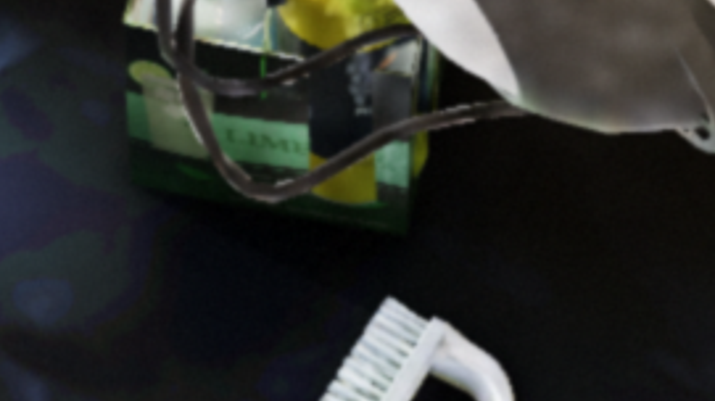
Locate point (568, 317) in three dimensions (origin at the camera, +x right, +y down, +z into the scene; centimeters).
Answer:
(8.1, 4.5, 185.2)

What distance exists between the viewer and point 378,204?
6.085 ft

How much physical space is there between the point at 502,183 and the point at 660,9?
82.7 centimetres

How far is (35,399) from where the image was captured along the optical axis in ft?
6.006

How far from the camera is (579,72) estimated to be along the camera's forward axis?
1069 mm

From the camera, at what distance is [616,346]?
1.846 metres

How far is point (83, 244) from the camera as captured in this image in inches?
73.57

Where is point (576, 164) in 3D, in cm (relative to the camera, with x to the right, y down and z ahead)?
(8.6, -1.4, 189.0)

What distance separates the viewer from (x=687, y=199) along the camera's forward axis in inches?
74.10

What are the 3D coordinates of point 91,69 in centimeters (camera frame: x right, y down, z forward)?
(-10.6, -5.2, 191.3)

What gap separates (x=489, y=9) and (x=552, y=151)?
832mm

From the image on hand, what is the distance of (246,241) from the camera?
187.0cm

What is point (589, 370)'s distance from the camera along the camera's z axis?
6.036ft

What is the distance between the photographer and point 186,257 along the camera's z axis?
186.6 cm
